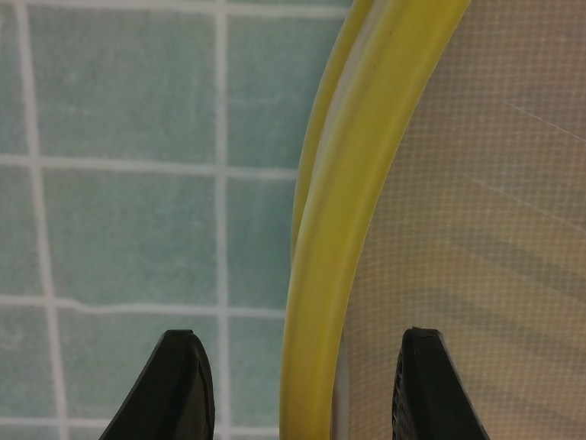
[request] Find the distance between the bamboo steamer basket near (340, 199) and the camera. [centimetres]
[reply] 7.9 cm.
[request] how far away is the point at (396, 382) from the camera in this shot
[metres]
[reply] 0.106 m.
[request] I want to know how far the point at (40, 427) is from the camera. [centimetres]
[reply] 20.9 cm.
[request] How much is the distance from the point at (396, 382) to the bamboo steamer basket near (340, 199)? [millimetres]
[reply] 39 mm.
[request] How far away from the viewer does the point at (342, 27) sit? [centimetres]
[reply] 13.1 cm.
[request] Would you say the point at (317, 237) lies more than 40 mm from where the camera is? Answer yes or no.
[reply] Yes.
